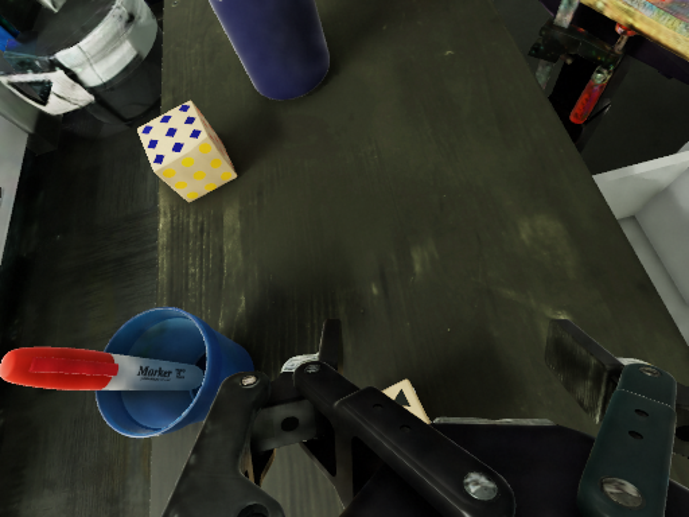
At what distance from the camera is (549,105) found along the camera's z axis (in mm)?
320

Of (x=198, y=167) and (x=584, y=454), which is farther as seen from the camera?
(x=198, y=167)

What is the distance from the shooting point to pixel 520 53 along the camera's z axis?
0.35 meters

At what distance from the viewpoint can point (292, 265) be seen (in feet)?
1.03

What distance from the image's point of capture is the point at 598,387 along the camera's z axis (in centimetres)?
11.7

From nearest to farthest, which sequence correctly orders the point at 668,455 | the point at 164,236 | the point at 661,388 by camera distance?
the point at 668,455
the point at 661,388
the point at 164,236

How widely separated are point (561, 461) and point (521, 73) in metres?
0.36

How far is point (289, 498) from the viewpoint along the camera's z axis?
24.8 cm

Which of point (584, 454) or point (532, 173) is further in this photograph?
point (532, 173)

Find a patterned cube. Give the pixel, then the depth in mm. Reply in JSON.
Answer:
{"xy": [189, 152], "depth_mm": 311}

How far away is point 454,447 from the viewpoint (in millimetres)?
74

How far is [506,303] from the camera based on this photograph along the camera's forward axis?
0.27m

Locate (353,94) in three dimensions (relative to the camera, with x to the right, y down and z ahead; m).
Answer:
(0.009, -0.169, 0.371)

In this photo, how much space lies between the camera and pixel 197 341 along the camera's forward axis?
28.0 cm

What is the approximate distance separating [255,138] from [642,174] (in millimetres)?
391

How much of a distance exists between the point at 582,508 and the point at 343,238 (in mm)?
259

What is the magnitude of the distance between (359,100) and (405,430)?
0.35 meters

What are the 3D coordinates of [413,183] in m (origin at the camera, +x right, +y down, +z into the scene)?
(0.061, -0.066, 0.319)

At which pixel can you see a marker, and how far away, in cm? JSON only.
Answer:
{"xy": [156, 378], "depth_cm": 24.1}
